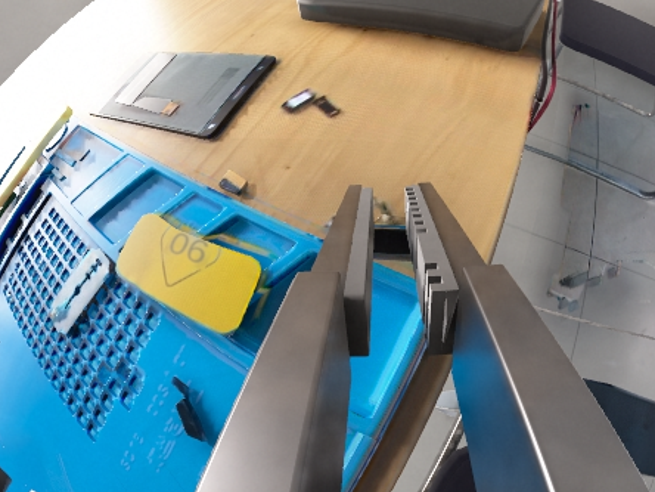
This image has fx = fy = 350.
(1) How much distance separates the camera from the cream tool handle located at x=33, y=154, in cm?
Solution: 16.8 cm from the camera.
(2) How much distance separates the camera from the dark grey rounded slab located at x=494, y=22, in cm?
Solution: 14.8 cm from the camera.
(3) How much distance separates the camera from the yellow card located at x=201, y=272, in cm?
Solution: 11.8 cm from the camera.
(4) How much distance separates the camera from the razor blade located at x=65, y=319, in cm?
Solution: 12.3 cm from the camera.
